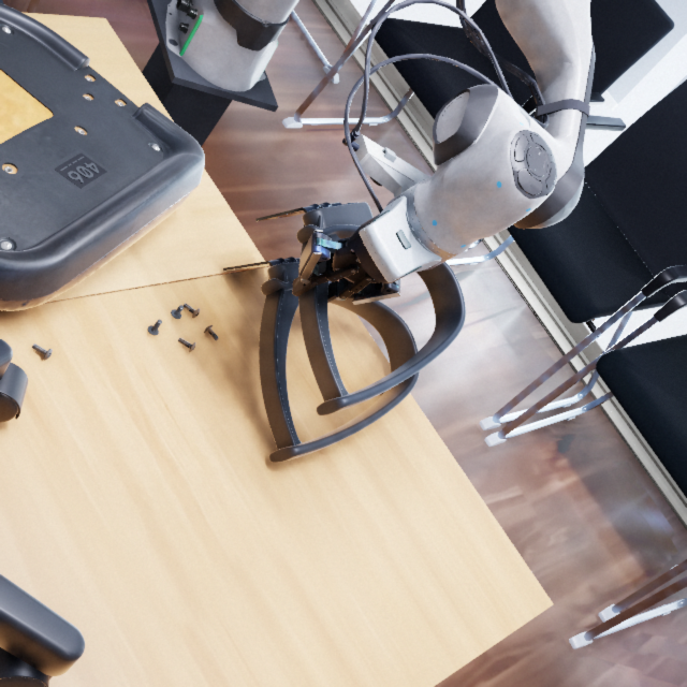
**Question:** What's the range from the camera to the black armrest at (450, 320) (feet)? Just the number.
**Answer:** 4.7

**Question:** What's the camera depth reading for the surface at (534, 242) (feet)? Just the number.
**Answer:** 8.9

**Question:** From where the camera sits, does the surface at (375, 667) lie nearer than the surface at (630, 307)? Return a boolean.
**Answer:** True

**Question:** Quick one: the surface at (238, 119) nearer the lens than the surface at (540, 651)? Return a boolean.
**Answer:** False

**Question:** How far off is the surface at (488, 424) from whoever took this picture (feet)? Just the number.
**Answer:** 9.4

**Question:** Distance of the surface at (472, 482) from the lens (feet)? Just the number.
**Answer:** 8.9

